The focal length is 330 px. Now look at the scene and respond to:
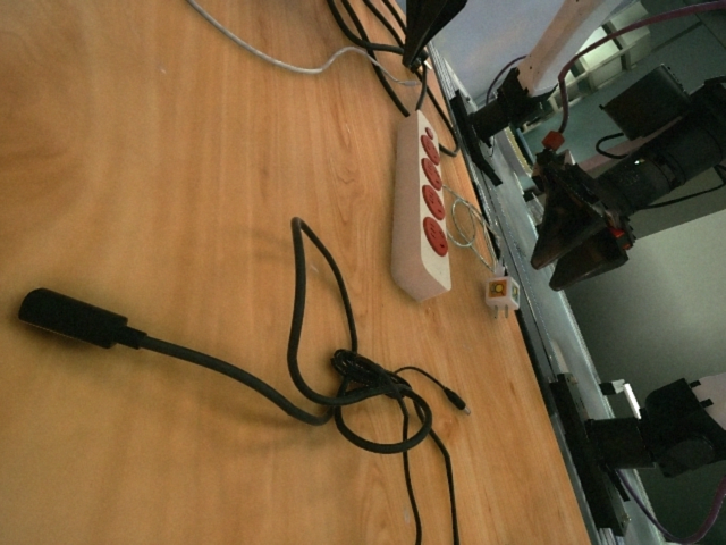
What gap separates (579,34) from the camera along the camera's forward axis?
487 millimetres

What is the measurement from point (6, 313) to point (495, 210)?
2.251ft

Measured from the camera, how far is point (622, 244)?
36.5cm

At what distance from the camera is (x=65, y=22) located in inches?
5.44

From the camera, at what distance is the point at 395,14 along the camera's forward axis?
1.758 ft

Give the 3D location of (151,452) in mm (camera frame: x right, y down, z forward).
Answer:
(-68, 58, 108)

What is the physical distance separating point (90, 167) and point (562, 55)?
0.647 m

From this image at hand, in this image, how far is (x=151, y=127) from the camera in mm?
151

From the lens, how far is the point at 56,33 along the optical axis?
0.438 ft

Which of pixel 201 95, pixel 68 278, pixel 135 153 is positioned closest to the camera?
pixel 68 278

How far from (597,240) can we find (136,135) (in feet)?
1.504

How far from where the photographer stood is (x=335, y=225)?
233mm

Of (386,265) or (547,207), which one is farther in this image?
(547,207)

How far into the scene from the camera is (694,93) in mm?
321

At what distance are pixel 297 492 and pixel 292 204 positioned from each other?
0.492 ft

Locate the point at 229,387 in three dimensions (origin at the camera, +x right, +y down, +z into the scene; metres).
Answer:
(-0.054, 0.047, 0.135)

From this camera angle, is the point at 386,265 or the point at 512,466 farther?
the point at 512,466
